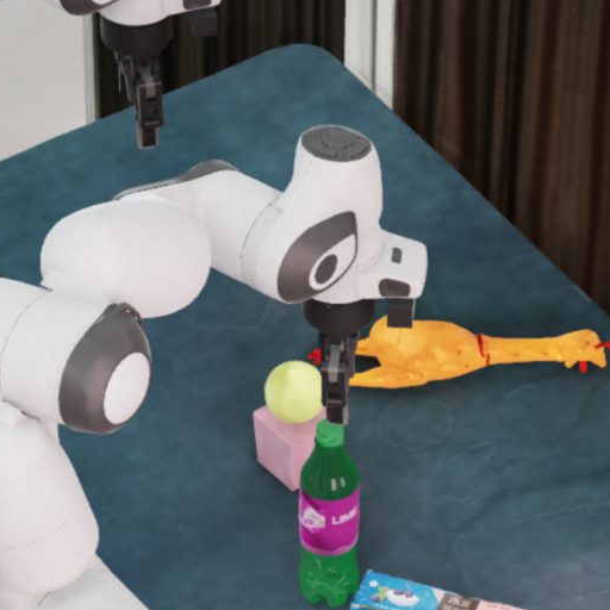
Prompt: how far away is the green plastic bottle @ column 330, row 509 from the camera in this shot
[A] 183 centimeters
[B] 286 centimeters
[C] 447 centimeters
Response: C

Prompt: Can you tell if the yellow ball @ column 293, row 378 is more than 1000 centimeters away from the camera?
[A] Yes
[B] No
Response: B

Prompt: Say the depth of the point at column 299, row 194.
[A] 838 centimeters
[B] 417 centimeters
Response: B

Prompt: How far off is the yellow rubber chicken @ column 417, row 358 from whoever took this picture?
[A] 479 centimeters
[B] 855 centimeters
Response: A

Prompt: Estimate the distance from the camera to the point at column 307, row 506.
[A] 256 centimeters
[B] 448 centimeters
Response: B

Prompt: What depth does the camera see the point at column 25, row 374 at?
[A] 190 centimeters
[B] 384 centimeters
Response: B

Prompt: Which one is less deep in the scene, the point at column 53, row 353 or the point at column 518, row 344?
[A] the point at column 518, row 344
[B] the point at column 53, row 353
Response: B

